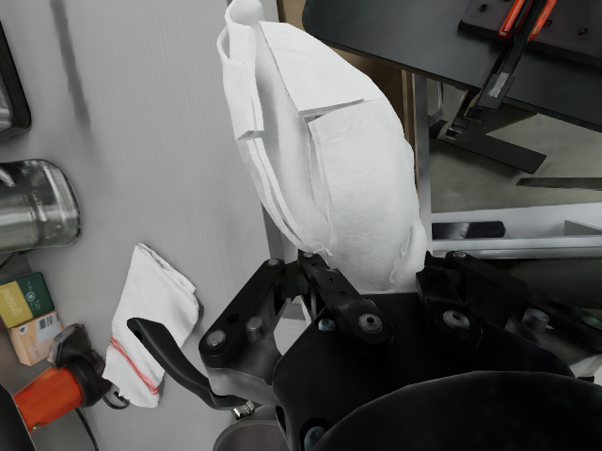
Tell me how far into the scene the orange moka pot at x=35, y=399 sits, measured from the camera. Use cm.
43.0 centimetres

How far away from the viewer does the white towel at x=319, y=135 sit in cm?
8.6 centimetres

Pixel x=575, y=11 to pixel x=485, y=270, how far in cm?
24.5 centimetres

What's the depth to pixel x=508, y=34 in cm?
20.1 centimetres

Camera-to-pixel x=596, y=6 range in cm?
18.0 centimetres

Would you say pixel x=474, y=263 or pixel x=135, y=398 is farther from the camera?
Pixel x=135, y=398

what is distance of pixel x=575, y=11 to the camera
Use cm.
18.5 centimetres

